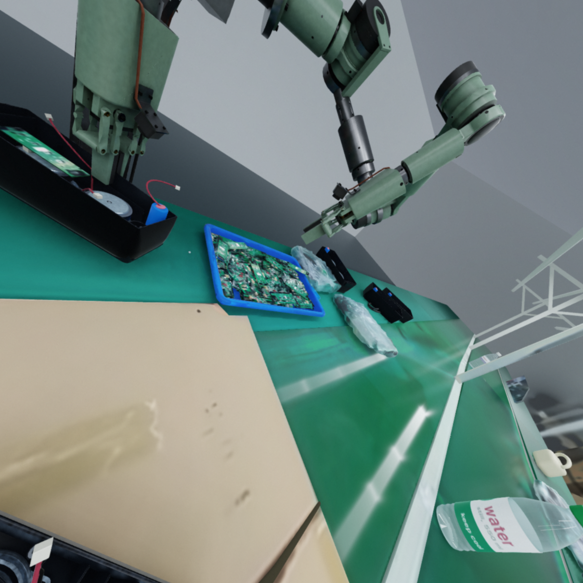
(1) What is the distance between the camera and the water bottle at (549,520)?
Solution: 311 millimetres
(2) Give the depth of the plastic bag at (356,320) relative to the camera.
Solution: 682 millimetres
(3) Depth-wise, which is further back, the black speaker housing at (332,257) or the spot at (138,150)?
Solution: the black speaker housing at (332,257)
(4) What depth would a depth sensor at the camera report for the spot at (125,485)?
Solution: 185 millimetres
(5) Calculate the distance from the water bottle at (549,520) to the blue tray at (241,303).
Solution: 625 millimetres
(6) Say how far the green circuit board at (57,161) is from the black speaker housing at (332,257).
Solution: 878 millimetres
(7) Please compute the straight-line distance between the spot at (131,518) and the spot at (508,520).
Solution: 574 millimetres
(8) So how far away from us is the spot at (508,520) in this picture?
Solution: 337 millimetres
